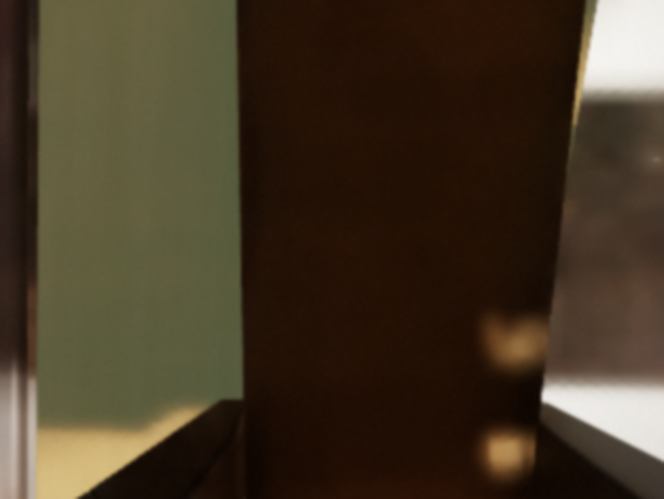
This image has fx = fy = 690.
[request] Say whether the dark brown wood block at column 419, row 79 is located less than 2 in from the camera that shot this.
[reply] No
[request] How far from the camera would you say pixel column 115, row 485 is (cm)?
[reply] 7.3 cm
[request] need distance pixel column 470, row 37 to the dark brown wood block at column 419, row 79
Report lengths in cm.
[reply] 0.8 cm
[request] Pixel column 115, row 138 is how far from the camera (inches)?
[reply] 4.9 in
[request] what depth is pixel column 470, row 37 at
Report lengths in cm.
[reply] 8.3 cm
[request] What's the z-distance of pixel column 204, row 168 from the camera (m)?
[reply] 0.127 m
